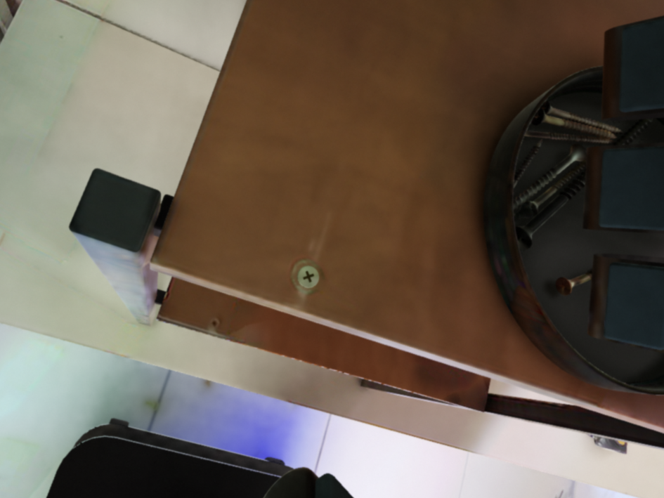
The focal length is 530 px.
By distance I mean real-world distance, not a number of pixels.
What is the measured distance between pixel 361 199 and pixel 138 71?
78.8cm

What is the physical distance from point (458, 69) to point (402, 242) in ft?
0.23

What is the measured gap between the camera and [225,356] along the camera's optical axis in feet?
2.69

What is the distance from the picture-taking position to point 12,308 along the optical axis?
0.74 m

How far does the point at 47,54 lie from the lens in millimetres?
810

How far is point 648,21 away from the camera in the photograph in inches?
5.47

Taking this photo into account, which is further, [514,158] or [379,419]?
[379,419]

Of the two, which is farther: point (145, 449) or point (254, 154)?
point (145, 449)

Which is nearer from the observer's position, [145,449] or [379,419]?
[379,419]

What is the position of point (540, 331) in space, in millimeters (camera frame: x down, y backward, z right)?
(28, -178, 70)

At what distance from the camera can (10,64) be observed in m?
0.79

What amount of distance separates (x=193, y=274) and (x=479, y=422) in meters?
0.89

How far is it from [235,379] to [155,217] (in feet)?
2.27

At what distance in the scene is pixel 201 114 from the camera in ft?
2.85

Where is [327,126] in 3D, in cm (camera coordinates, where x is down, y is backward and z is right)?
(-4.1, -17.8, -0.2)

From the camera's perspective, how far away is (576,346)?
19.3cm

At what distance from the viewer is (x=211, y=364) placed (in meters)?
0.81
